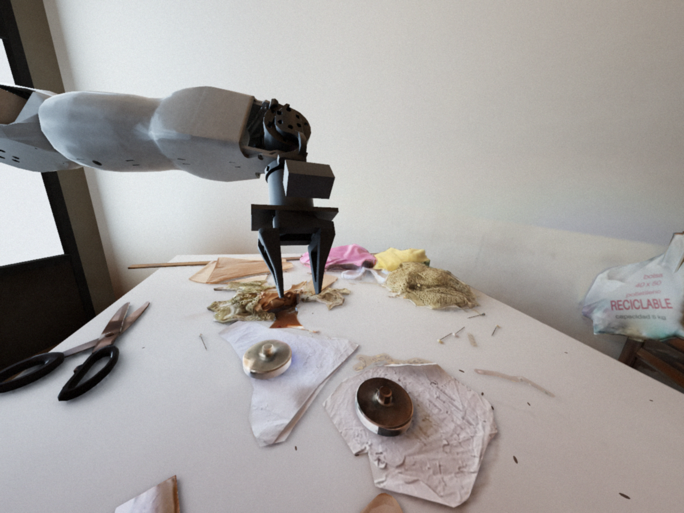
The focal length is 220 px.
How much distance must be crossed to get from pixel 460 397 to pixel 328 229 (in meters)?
0.283

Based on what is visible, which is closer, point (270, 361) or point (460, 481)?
point (460, 481)

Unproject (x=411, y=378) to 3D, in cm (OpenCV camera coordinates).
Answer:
(10.1, 17.6, 32.2)

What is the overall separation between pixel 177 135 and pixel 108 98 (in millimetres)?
117

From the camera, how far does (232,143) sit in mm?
277

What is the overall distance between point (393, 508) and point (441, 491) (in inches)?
1.90

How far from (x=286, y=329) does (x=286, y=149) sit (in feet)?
0.988

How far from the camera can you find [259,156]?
0.294 metres

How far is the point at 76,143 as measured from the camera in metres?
0.297

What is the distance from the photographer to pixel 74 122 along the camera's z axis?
286 mm

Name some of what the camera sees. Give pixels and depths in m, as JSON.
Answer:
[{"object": "dark metal weight", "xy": [375, 402], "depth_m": 0.268}, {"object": "black handled scissors", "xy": [106, 344], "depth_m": 0.337}, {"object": "flat reddish-brown scrap", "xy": [287, 317], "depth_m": 0.455}]

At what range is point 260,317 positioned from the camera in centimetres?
44.2

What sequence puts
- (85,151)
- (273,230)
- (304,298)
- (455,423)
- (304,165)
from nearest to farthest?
(304,165)
(273,230)
(455,423)
(85,151)
(304,298)

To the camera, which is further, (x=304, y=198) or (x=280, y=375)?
(x=280, y=375)

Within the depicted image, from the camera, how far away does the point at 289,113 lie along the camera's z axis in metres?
0.286

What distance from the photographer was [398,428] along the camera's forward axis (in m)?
0.241

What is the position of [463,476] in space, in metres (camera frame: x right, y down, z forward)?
(0.116, 0.210, 0.213)

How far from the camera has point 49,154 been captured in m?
0.327
